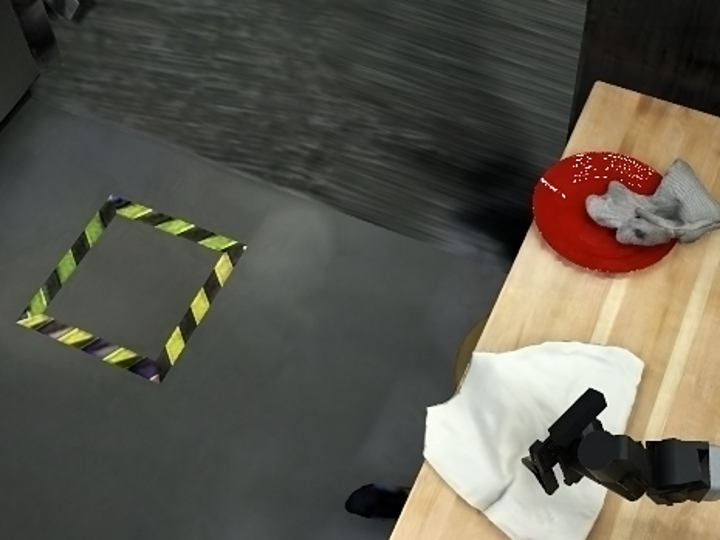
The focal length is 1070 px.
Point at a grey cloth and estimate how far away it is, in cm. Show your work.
Location: (692, 215)
Opposite edges: (608, 227), (708, 192)
Size in pixels = sqrt((708 - 608)**2 + (227 - 192)**2) = 106 px
Real size ~ 19.8 cm
Depth = focal length * real size / size in pixels = 1070 * 19.8 / 106 = 199.9 cm
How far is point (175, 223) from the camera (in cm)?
320.0
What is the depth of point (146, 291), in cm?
307.0
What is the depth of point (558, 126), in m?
3.38
